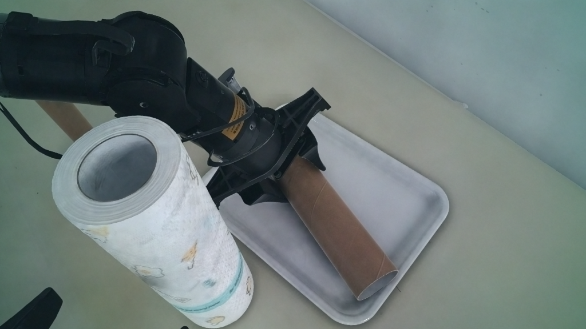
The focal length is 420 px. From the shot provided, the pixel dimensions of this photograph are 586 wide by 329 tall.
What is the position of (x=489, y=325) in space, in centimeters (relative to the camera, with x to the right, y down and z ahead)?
(19.5, 16.1, 41.3)

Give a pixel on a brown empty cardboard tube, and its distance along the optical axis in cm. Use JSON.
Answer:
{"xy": [346, 239], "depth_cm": 41.1}

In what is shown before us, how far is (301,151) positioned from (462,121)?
0.26 meters

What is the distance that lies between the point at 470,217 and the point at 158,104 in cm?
36.4

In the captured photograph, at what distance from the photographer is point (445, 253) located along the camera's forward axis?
455 millimetres

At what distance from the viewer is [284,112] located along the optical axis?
42.4cm

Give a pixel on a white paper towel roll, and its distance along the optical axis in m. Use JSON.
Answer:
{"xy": [153, 208], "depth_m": 0.239}

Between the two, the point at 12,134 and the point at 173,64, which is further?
the point at 12,134

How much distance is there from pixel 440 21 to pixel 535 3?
12.0 centimetres

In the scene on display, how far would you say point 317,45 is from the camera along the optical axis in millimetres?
651

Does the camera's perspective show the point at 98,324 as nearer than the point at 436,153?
Yes

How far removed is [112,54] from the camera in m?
0.29

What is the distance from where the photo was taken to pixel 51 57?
270 millimetres

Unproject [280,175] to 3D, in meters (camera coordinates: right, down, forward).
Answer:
(-0.012, 0.010, 0.410)

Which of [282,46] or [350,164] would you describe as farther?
[282,46]

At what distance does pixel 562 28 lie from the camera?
15.38 inches

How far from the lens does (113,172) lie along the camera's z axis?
0.948 ft

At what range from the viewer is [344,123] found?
0.56 meters

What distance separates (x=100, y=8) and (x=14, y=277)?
1.626ft
